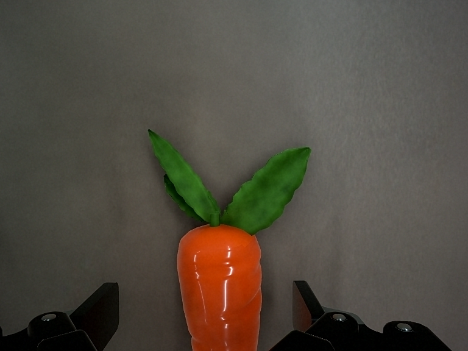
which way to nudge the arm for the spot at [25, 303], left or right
Left

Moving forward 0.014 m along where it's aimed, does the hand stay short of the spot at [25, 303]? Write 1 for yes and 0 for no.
1

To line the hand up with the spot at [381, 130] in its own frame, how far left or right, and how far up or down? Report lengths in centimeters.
Right 9.6 cm and up 8.2 cm

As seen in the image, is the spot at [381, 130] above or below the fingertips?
Above

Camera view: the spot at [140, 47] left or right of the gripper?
Left

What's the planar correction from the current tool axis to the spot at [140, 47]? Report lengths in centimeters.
Left 4.0 cm and up 12.8 cm

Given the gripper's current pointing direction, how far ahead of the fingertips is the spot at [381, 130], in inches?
1.2 in

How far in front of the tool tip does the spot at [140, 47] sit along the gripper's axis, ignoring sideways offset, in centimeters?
3.1 cm

